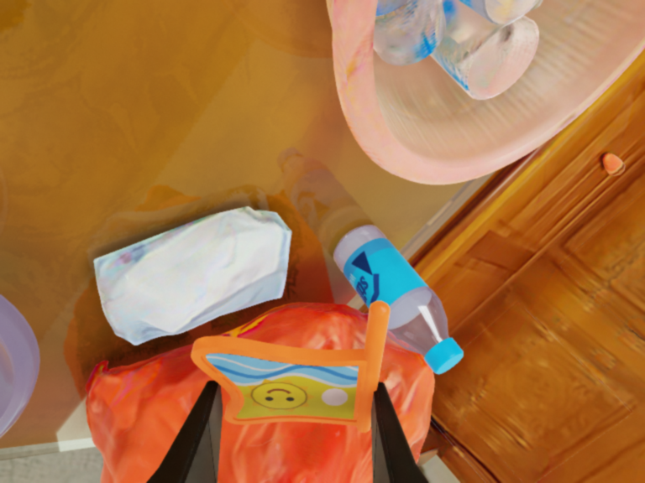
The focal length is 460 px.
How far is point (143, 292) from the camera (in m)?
0.32
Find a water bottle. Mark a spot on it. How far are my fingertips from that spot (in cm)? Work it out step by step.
Where the fingertips would meet: at (298, 417), depth ≈ 13.1 cm
Water bottle: at (387, 283), depth ≈ 42.0 cm
Forward = object depth − fingertip depth = 42.0 − 13.1 = 28.9 cm
Right of the fingertips ≈ 6.6 cm
Down from the fingertips ≈ -1.1 cm
Total distance = √(forward² + right² + down²) = √(28.9² + 6.6² + (-1.1)²) = 29.7 cm
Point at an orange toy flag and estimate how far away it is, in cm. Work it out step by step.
Position in the image: (348, 392)
Opposite edges: (190, 355), (380, 367)
Size in the image = √((380 − 190)² + (367 − 355)²) = 190 px
Actual size ≈ 4.6 cm
Depth = focal length × actual size / size in the image = 460 × 4.6 / 190 = 11.1 cm
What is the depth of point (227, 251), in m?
0.35
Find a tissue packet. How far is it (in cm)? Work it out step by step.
Position in the image: (147, 298)
Opposite edges: (102, 307), (290, 240)
Size in the image = √((290 − 102)² + (307 − 240)²) = 200 px
Actual size ≈ 14.5 cm
Depth = focal length × actual size / size in the image = 460 × 14.5 / 200 = 33.4 cm
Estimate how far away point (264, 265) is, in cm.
37.6
